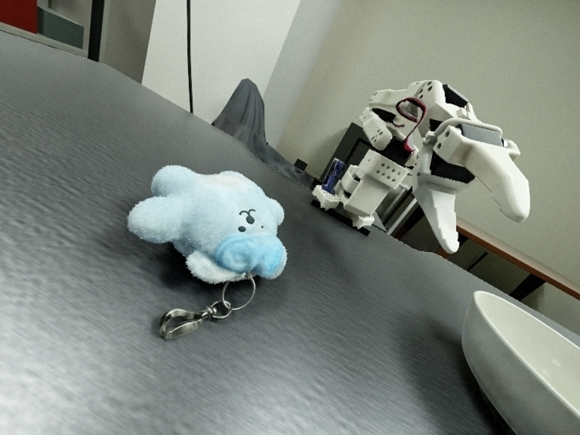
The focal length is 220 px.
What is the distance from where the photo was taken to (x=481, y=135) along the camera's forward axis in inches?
6.47

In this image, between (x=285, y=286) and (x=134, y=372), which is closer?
(x=134, y=372)

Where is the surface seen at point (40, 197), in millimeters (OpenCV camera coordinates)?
(-141, -11, 124)

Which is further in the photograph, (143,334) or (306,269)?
(306,269)

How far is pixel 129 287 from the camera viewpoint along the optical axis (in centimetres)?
10.5

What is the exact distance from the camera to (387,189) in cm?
28.7

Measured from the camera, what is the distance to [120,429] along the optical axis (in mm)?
68

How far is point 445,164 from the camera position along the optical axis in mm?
179

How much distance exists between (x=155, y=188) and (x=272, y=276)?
0.087m

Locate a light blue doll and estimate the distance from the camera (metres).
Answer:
[237,239], 0.113 metres

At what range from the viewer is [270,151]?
123.6cm

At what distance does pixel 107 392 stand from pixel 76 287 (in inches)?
1.86

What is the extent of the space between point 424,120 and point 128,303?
264mm

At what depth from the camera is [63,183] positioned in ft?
0.460

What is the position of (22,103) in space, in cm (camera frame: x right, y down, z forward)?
(-24.1, -10.3, 19.8)

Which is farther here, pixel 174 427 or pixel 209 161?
pixel 209 161

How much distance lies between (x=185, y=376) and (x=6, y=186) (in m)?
0.142

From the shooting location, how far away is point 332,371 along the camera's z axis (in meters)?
0.117
